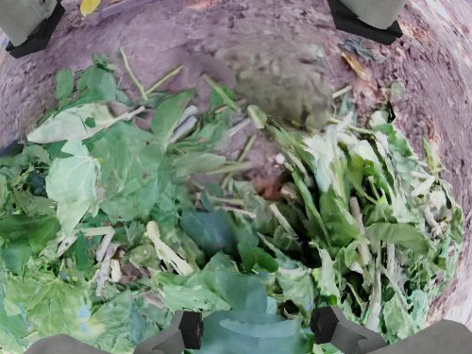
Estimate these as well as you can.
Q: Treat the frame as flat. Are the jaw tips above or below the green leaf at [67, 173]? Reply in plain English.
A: In the frame, the jaw tips are below the green leaf at [67, 173].
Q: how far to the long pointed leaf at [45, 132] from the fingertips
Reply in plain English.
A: Roughly 14.9 in.
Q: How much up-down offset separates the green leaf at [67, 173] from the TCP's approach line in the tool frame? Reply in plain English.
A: Jog 2.7 in up.
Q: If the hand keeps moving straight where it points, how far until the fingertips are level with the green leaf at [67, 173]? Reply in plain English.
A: Around 5.4 in to go.
